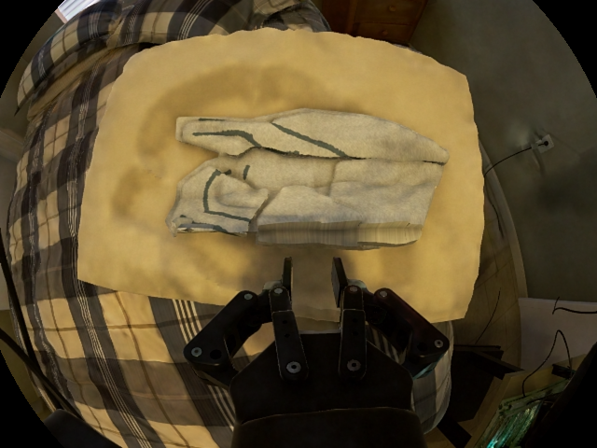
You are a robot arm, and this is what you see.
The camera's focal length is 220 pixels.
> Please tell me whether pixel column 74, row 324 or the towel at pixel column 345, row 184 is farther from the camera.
Pixel column 74, row 324 lies farther out.
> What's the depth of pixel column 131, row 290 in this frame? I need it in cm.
Somewhere near 25.8 cm.
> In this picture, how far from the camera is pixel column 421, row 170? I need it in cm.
That's 24.5 cm.
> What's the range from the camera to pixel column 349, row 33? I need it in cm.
Around 100.2 cm.
